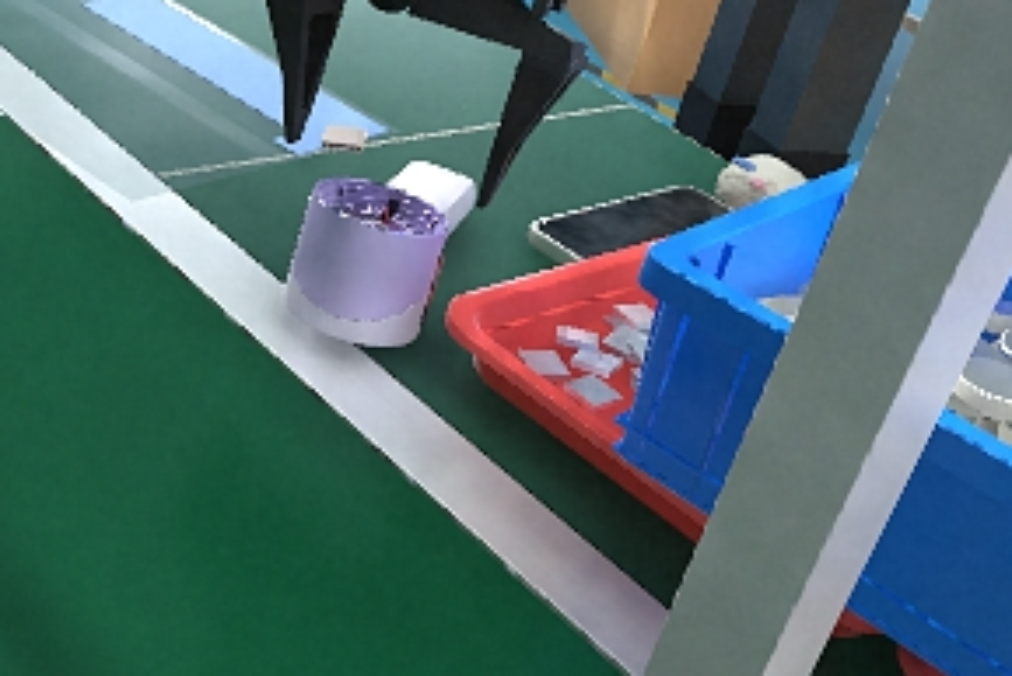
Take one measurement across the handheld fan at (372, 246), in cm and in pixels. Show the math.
True size: about 6.7 cm
Endpoints: (301, 217), (438, 273)
Size in the image = sqrt((438 - 301)^2 + (273 - 217)^2) = 148 px
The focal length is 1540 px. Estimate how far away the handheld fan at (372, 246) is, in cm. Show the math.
Distance from the camera = focal length * true size / size in the image = 1540 * 6.7 / 148 = 69.7 cm
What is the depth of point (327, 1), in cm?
67.9
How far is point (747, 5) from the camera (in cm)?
135.2
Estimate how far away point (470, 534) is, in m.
0.61
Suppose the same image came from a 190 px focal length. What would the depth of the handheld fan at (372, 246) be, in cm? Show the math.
Distance from the camera = focal length * true size / size in the image = 190 * 6.7 / 148 = 8.6 cm
